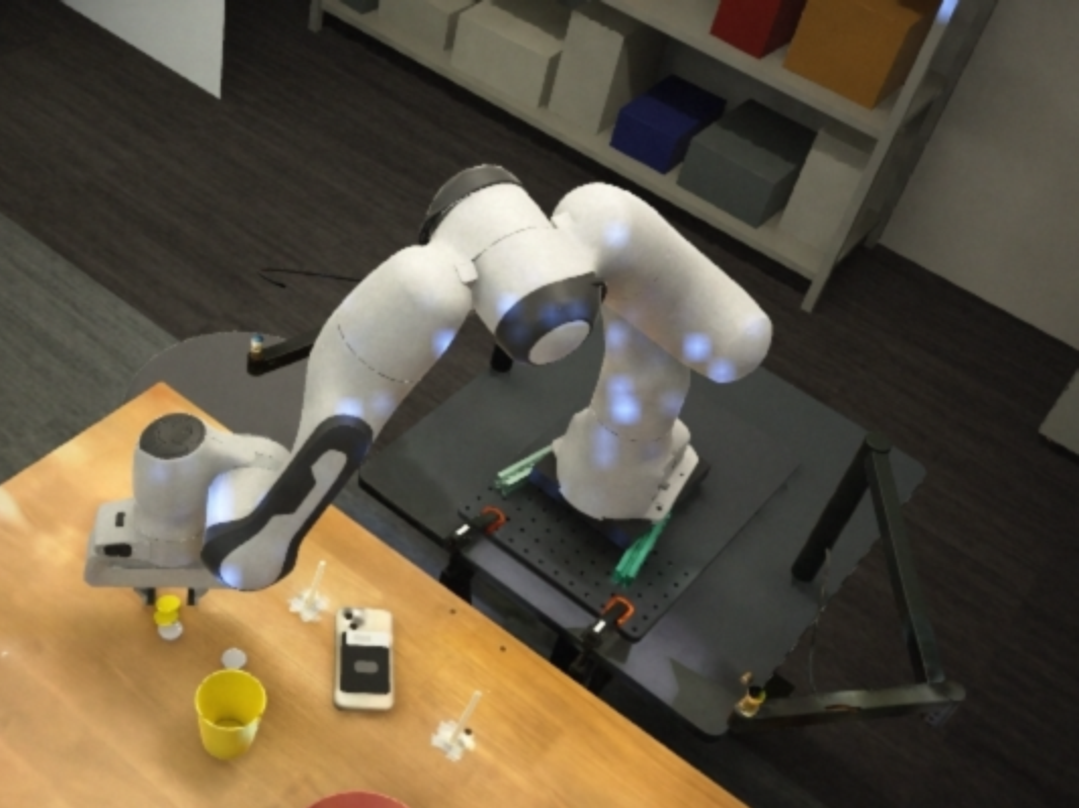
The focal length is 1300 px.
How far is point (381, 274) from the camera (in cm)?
124.9
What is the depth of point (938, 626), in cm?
277.6
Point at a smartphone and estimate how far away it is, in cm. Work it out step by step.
Location: (365, 667)
Edges: (334, 661), (392, 661)
Size in pixels = 392 - 334 = 58 px
Actual size ≈ 7.1 cm
Depth = focal length · actual size / size in pixels = 1300 · 7.1 / 58 = 159.1 cm
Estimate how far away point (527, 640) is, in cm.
257.8
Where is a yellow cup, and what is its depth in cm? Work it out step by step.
Location: (223, 736)
Edges: (229, 670), (229, 759)
Size in pixels = 759 - 670 = 89 px
Actual size ≈ 9.8 cm
Depth = focal length · actual size / size in pixels = 1300 · 9.8 / 89 = 143.1 cm
